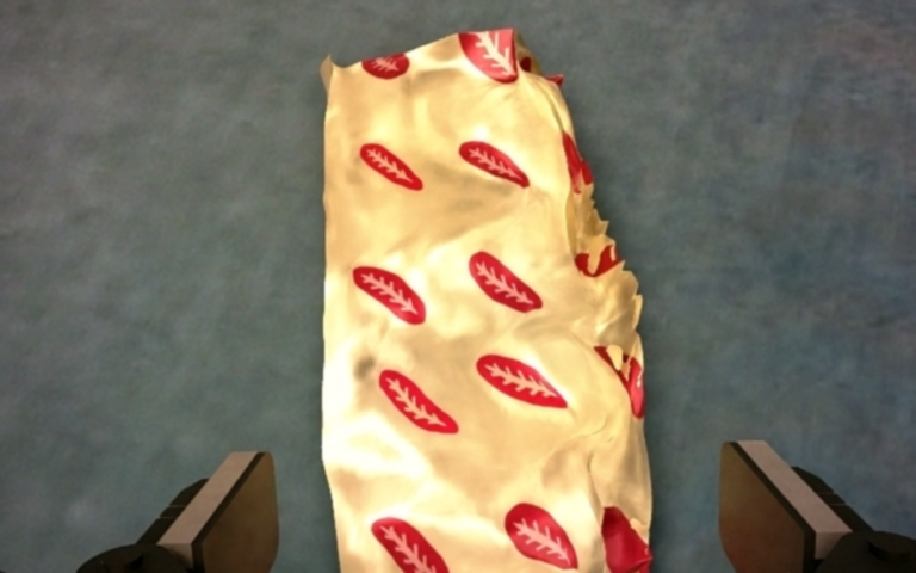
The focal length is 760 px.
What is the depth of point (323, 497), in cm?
20.4
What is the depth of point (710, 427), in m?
0.208
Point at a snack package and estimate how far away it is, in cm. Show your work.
Pixel: (490, 233)
Edge pixels: (324, 304), (641, 299)
Apparent size = sqrt((641 - 324)^2 + (304 - 299)^2) = 317 px
Physical size ≈ 8.1 cm
Depth = focal length * physical size / apparent size = 760 * 8.1 / 317 = 19.4 cm
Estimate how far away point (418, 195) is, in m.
0.208
